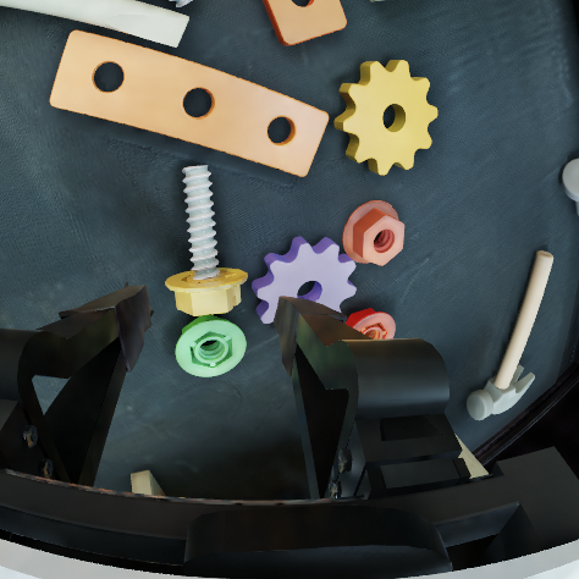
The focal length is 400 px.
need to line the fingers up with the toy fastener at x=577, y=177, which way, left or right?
right

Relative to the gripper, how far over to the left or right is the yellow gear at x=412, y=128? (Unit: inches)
Just about 4 inches to the right.

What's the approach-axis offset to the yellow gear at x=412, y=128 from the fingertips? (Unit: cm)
Something like 4 centimetres.

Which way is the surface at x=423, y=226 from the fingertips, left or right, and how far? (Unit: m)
Approximately 0.11 metres to the right.

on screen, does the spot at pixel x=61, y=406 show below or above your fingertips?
In the 2D image, the spot at pixel x=61, y=406 is below the fingertips.

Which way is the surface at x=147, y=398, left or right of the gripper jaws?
Looks like left.

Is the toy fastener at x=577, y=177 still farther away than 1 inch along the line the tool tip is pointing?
Yes

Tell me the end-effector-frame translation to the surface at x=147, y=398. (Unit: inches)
The gripper should go 2 inches to the left, 3 inches down and 1 inch forward.

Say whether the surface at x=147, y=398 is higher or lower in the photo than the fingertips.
The surface at x=147, y=398 is lower in the photo.

